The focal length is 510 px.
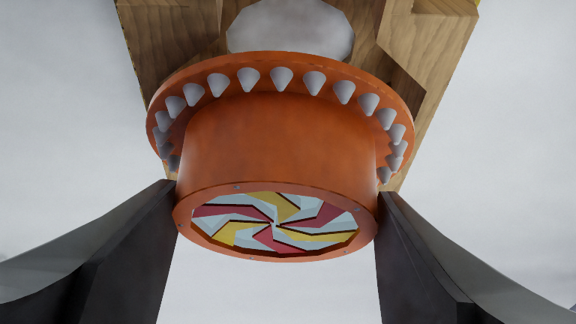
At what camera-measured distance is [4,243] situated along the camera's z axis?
34.2 cm

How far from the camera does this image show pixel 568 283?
41.2 cm

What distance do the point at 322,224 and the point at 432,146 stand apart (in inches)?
4.92

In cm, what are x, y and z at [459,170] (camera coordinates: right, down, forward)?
(8.9, 0.4, 26.7)

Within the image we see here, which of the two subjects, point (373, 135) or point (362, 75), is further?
point (373, 135)

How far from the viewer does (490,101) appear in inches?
8.67

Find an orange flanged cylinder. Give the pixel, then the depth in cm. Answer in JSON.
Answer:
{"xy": [238, 163], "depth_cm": 12.2}

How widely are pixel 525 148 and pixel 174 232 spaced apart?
18.4 cm

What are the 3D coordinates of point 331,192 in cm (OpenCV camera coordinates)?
(1.0, 0.7, 12.2)

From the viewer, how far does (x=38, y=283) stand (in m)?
0.076

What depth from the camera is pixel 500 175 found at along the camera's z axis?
0.271 m

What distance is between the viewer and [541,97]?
218mm

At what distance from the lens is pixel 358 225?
13.8 cm

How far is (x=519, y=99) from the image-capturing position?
219 millimetres

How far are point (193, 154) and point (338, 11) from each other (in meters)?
0.080

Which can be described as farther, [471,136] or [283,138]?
[471,136]

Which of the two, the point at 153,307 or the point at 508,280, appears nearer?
the point at 508,280

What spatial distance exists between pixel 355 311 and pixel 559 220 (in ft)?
0.703
